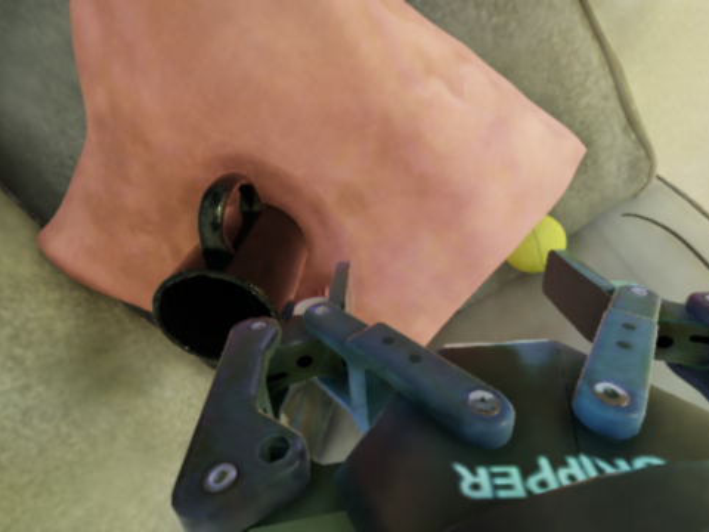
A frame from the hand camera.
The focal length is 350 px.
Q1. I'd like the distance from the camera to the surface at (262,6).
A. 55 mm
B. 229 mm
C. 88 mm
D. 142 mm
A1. B.

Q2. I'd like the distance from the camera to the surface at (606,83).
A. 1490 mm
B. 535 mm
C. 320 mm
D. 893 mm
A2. C.

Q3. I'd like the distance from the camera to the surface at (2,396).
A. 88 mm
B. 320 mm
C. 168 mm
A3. B.

